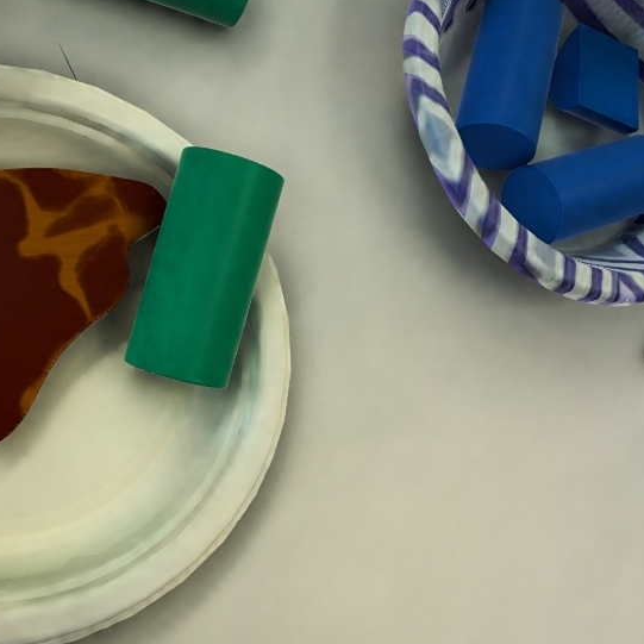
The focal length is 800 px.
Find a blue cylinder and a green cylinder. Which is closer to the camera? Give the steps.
Blue cylinder: at (623, 183), depth ≈ 28.2 cm
Green cylinder: at (177, 304), depth ≈ 20.7 cm
Compare the depths: 20.7 < 28.2
Closer: green cylinder
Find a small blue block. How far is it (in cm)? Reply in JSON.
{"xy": [606, 98], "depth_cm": 30.2}
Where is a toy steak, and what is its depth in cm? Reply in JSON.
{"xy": [33, 268], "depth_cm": 21.1}
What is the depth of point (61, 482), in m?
0.215
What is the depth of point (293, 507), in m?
0.243
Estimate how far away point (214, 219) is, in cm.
20.7
